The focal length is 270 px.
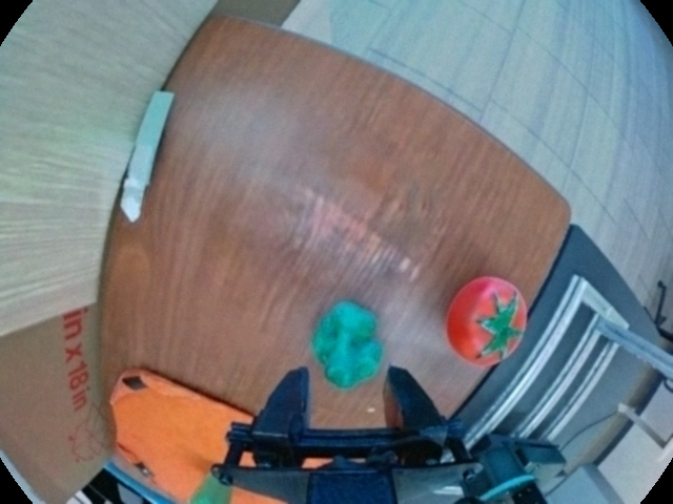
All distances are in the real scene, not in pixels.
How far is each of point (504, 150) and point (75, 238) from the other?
0.329m

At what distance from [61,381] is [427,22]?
1.376 m

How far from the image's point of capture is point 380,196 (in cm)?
17.0

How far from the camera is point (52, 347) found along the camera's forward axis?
0.136m

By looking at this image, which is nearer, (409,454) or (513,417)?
(409,454)

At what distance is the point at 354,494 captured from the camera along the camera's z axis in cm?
5.9

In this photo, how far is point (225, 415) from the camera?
0.203 meters

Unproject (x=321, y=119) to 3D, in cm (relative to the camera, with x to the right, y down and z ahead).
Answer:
(-1.0, -8.6, 16.1)

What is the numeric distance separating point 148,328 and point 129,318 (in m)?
0.024

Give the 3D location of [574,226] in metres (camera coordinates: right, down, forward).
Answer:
(0.282, -0.031, 0.234)

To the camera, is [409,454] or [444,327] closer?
[409,454]

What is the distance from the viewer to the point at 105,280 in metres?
0.187

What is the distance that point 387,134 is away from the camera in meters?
0.162

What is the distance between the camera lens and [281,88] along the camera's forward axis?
0.157 meters

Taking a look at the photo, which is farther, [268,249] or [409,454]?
[268,249]

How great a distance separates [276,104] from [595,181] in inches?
58.83

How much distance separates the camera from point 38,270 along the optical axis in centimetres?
11.0

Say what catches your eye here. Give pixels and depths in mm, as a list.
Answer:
- red tomato (493,320): 137 mm
- teal-green vegetable (348,339): 154 mm
- small pale strip (130,191): 168 mm
